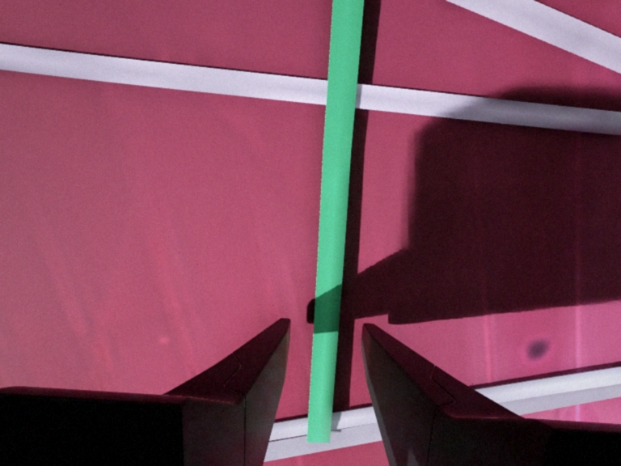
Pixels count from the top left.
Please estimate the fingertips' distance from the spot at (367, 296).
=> About 0.023 m.
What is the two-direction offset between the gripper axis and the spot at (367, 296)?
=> Right: 0.018 m / up: 0.013 m.
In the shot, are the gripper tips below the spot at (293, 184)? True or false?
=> True.
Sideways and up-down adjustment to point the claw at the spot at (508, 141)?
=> Right: 0.069 m / up: 0.075 m.
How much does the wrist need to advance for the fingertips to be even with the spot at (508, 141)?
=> About 0.009 m.
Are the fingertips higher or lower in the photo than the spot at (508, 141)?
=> Lower.
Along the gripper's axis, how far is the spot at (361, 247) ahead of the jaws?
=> About 0.007 m.
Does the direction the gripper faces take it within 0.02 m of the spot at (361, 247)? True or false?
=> False.
